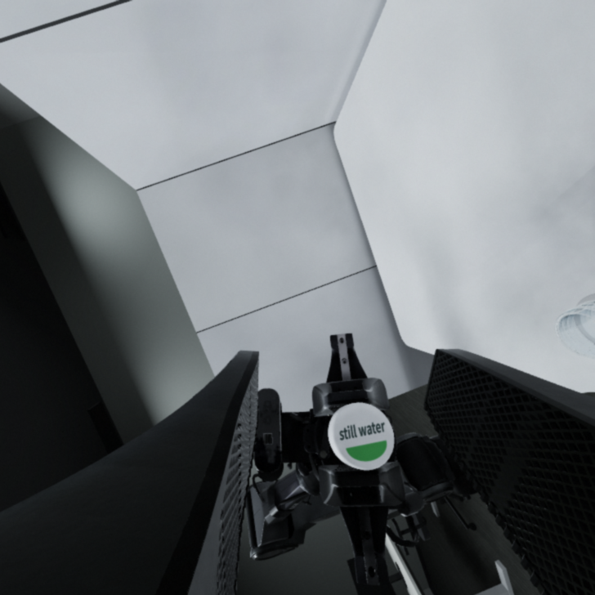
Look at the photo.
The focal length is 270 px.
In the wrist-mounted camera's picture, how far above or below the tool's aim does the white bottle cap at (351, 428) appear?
Down: 5.2 centimeters
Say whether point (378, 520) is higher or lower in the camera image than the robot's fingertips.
Lower
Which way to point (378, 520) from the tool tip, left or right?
Right
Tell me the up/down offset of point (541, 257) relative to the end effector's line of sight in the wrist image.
Up: 0.6 centimeters
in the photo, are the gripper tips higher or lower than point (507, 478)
Higher
